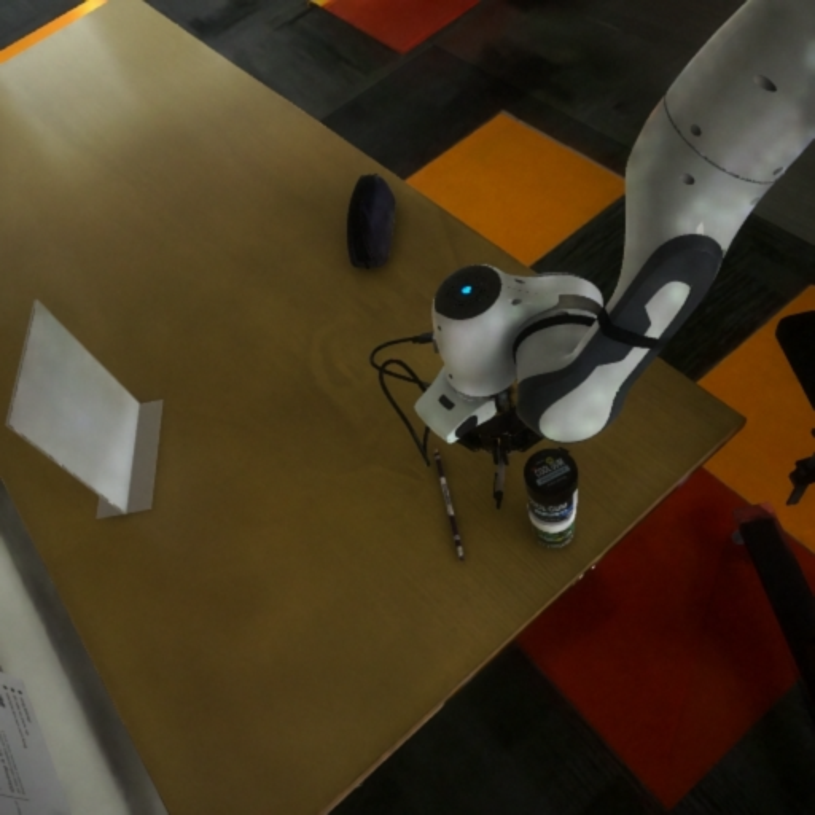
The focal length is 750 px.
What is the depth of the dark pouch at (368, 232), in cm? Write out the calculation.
Real span ≈ 18.0 cm
Endpoints: (365, 267), (375, 173)
Apparent span = √((375 − 365)² + (267 − 173)²) = 95 px
Distance from the camera = focal length × real span ÷ apparent span = 750 × 18.0 ÷ 95 = 142.1 cm
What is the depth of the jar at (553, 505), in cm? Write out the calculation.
Real span ≈ 5.5 cm
Endpoints: (530, 507), (576, 504)
Apparent span = √((576 − 530)² + (507 − 504)²) = 46 px
Distance from the camera = focal length × real span ÷ apparent span = 750 × 5.5 ÷ 46 = 89.7 cm
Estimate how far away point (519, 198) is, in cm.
242.7
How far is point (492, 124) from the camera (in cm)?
264.7
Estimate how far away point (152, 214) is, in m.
1.557
